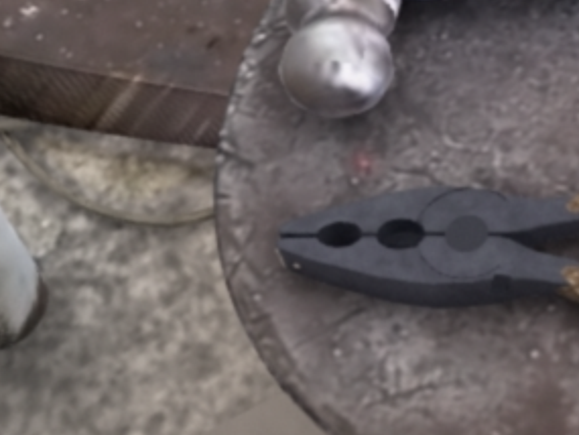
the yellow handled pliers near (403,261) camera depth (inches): 19
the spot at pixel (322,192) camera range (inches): 21
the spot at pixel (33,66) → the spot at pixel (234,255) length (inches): 15
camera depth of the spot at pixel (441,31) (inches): 21
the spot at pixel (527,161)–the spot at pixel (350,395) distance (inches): 3
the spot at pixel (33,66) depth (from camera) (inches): 35
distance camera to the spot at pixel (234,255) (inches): 20
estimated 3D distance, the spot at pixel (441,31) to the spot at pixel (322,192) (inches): 2
